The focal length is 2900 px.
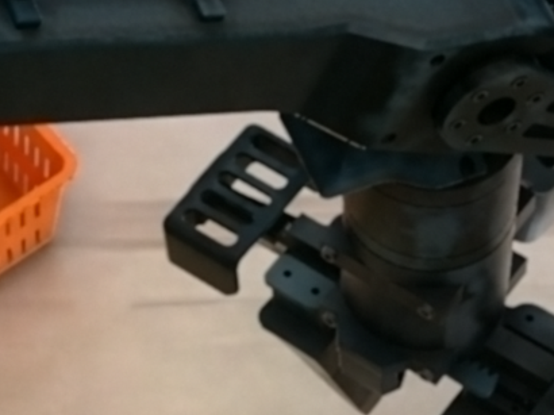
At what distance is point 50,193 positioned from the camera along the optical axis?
1132 mm

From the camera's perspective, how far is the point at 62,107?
2.596 feet

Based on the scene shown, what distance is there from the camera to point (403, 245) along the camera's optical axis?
36.31 inches

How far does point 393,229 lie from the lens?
3.009 ft

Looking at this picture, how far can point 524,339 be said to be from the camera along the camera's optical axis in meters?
0.988

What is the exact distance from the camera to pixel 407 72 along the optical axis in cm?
82.6

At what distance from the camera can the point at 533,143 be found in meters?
0.871

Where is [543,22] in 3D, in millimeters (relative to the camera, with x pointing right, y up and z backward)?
(77, 53, -839)

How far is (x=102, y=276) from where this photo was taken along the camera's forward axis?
3.858 feet

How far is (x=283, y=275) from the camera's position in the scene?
100.8 centimetres
